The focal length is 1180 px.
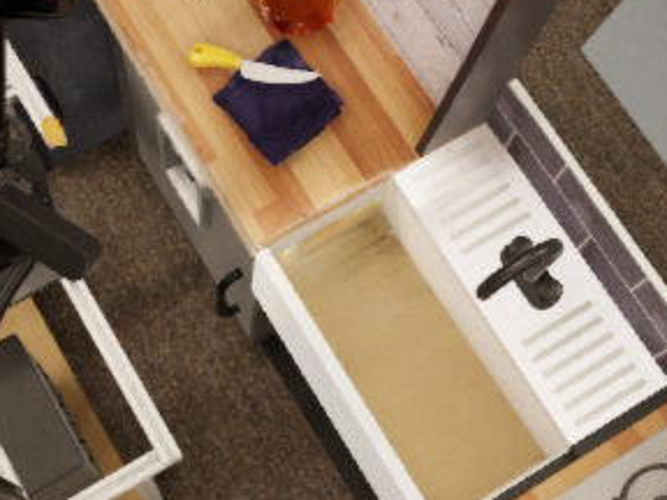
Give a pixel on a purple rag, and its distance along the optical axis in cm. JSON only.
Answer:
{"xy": [281, 107], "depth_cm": 121.5}

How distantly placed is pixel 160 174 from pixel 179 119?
0.421 meters

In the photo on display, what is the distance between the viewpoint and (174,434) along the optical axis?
1.641 metres

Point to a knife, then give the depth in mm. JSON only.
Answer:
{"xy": [223, 56], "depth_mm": 1219}

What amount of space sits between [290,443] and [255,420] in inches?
2.29

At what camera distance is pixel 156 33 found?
123.6 cm

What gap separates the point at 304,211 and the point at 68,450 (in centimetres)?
34.1

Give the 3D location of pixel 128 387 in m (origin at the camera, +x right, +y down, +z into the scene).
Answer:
(-0.197, 0.133, 1.126)

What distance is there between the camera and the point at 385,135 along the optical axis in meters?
1.227

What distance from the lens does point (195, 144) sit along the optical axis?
120.4 cm

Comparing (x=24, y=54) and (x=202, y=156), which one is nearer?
(x=202, y=156)

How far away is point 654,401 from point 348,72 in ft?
1.478

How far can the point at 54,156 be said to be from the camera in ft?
5.580

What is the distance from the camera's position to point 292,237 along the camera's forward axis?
1219 mm

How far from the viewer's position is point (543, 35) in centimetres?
187.3

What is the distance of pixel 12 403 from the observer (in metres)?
1.197

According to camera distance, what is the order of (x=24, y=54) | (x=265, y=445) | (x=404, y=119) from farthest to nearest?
(x=265, y=445) → (x=24, y=54) → (x=404, y=119)

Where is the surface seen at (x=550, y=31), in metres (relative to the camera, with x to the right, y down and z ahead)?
(0.341, -0.346, 1.877)

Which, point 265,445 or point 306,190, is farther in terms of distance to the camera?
point 265,445
